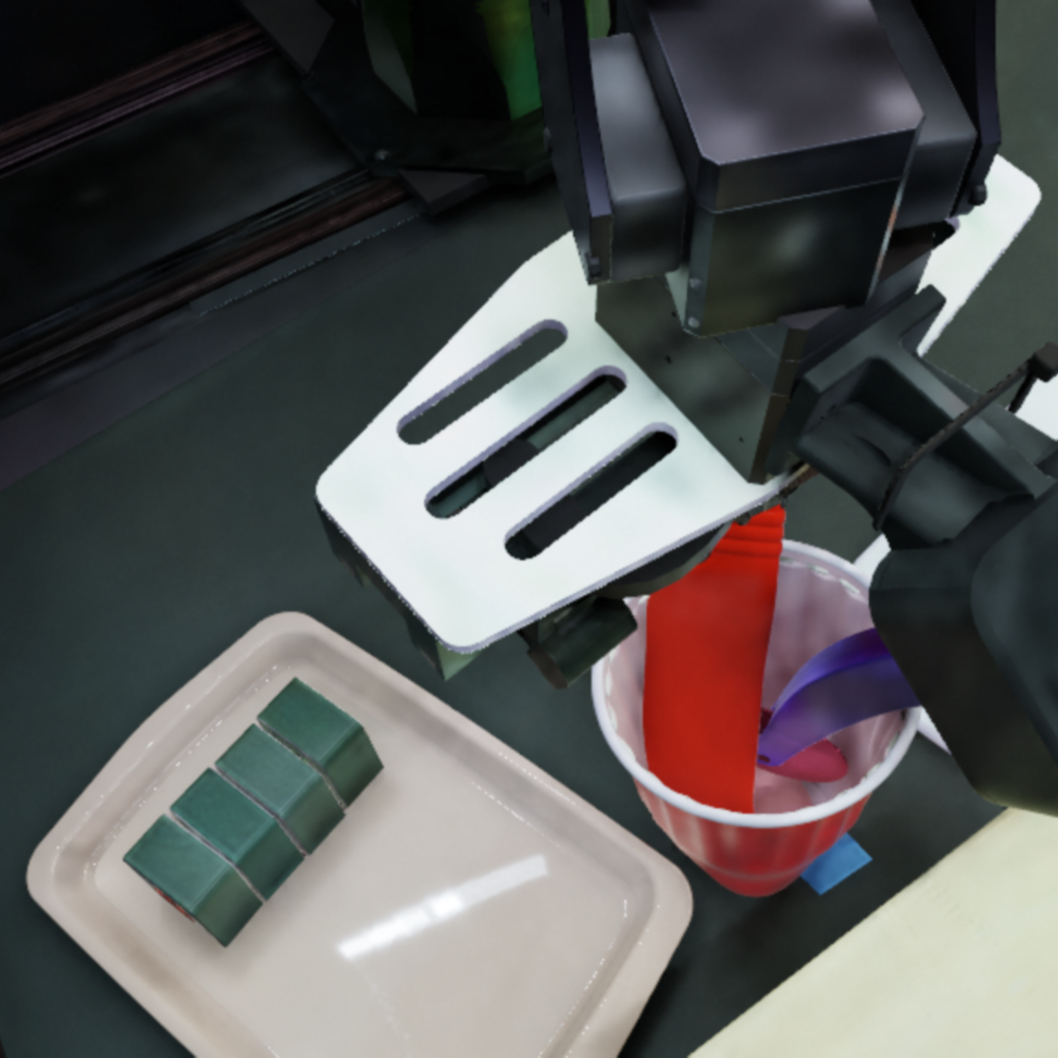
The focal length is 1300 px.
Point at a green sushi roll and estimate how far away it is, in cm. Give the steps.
Location: (206, 803)
Endpoints: (190, 786), (288, 877)
Span in the image = sqrt((288 - 190)^2 + (877 - 786)^2) = 134 px
True span ≈ 5.0 cm
Distance = focal length * true span / span in the image = 1300 * 5.0 / 134 = 48.5 cm
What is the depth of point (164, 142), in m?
0.766
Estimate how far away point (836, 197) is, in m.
0.165
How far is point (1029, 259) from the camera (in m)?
0.634
